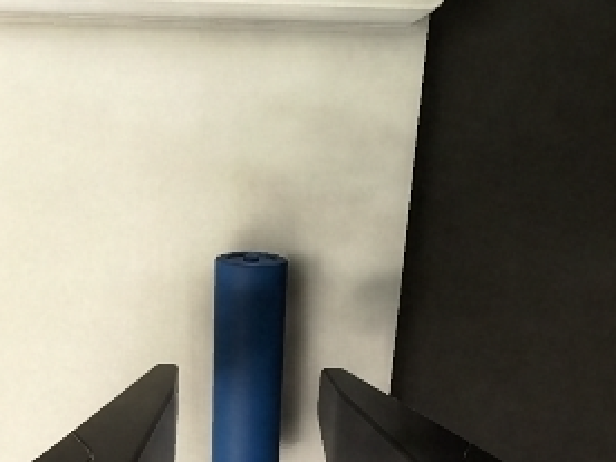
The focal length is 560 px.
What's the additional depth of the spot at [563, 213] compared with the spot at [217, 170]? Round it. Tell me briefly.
Roughly 2 cm.
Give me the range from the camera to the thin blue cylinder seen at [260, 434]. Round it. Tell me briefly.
Roughly 11 cm from the viewpoint.
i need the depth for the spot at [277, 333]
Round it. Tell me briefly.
I'd estimate 11 cm.
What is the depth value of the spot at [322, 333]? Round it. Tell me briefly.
Roughly 13 cm from the viewpoint.
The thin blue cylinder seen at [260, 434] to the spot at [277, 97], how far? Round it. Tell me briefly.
Best guess: 7 cm.
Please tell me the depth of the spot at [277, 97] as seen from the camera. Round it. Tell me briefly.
Roughly 12 cm from the viewpoint.
